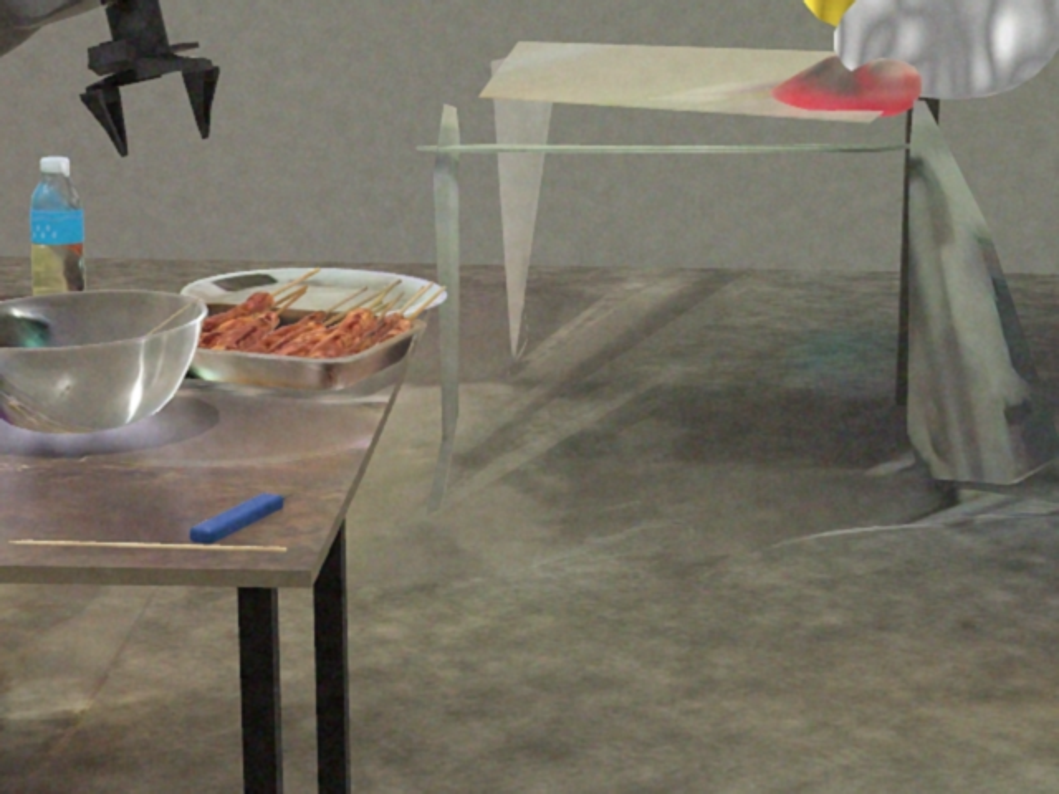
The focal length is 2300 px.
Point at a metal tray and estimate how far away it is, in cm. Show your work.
Location: (300, 377)
Edges: (191, 378), (408, 350)
Apparent size = sqrt((408 - 191)^2 + (378 - 350)^2) = 219 px
Physical size ≈ 22.5 cm
Depth = focal length * physical size / apparent size = 2300 * 22.5 / 219 = 236.3 cm
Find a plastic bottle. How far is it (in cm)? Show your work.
Location: (63, 202)
Edges: (31, 236), (84, 234)
Apparent size = sqrt((84 - 31)^2 + (236 - 234)^2) = 53 px
Physical size ≈ 5.7 cm
Depth = focal length * physical size / apparent size = 2300 * 5.7 / 53 = 247.4 cm
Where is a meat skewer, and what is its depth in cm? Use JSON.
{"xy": [275, 336], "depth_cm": 237.3}
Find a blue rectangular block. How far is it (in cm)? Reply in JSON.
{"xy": [209, 536], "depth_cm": 177.9}
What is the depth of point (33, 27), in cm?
250.1
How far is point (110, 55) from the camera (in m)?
2.332
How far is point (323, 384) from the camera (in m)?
2.247
